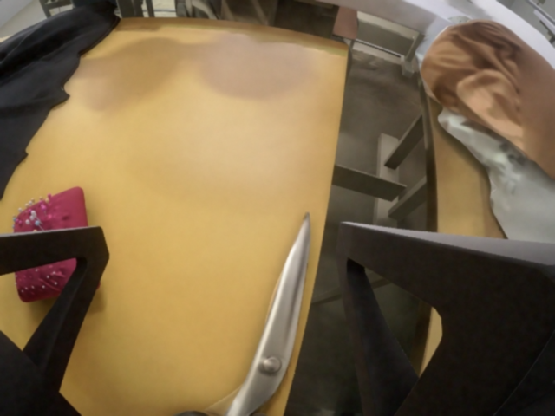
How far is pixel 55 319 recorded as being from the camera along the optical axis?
0.06 m

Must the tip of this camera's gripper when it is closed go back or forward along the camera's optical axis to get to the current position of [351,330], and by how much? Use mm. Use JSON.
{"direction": "back", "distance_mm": 22}

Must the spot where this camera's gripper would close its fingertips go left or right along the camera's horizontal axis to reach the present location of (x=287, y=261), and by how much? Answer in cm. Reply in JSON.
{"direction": "right", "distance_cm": 3.1}

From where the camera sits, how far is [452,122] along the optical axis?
25.6 cm

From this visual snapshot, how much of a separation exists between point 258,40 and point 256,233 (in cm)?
26.6

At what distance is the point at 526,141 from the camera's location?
0.684 feet

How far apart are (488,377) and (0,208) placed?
0.37 metres

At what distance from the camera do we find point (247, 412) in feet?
0.48

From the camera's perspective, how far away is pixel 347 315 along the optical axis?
75 millimetres

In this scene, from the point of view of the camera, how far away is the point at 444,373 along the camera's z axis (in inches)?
1.11

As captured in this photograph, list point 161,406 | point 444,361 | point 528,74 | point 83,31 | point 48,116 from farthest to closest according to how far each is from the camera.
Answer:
point 83,31 → point 48,116 → point 528,74 → point 161,406 → point 444,361

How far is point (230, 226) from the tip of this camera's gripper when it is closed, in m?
0.12

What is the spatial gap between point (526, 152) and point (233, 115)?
0.33 m

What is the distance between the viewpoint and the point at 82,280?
3.03 inches

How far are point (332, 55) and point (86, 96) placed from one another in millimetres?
319

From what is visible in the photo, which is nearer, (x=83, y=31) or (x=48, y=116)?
(x=48, y=116)

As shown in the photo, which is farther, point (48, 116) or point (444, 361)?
point (48, 116)

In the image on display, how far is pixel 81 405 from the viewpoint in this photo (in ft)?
0.45

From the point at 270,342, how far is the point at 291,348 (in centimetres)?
1.6

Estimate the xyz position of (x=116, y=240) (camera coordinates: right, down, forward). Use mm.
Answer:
(-132, 27, 196)

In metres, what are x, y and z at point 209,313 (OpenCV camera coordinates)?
(-0.049, 0.076, 0.183)

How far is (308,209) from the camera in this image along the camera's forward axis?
8.77 inches

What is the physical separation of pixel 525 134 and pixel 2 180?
59.6cm

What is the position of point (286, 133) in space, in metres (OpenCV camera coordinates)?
(0.009, -0.071, 0.253)

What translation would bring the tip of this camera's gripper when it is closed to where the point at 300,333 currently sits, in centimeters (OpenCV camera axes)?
(4.1, 7.8, 9.0)

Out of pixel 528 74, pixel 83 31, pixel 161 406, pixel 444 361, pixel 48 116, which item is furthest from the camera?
pixel 83 31

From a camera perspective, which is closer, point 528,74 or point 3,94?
point 528,74
